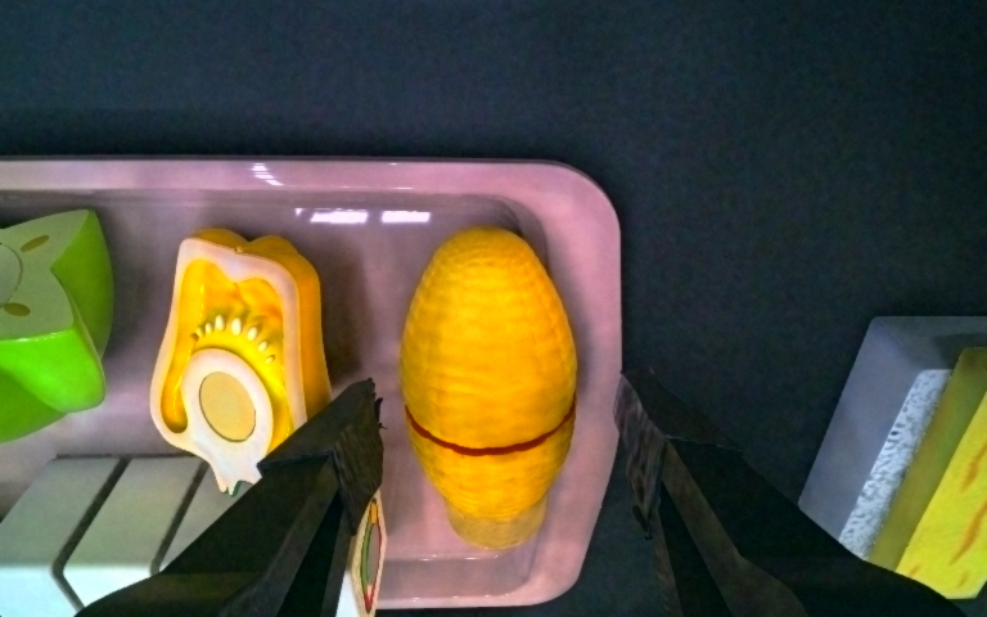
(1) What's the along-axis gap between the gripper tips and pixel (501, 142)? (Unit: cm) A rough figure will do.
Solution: 2 cm
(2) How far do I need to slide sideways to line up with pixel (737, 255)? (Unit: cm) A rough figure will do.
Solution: 5 cm to the right
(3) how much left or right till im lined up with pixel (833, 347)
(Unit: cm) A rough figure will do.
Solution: 8 cm to the right
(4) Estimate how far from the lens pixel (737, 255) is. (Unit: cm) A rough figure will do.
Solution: 14 cm
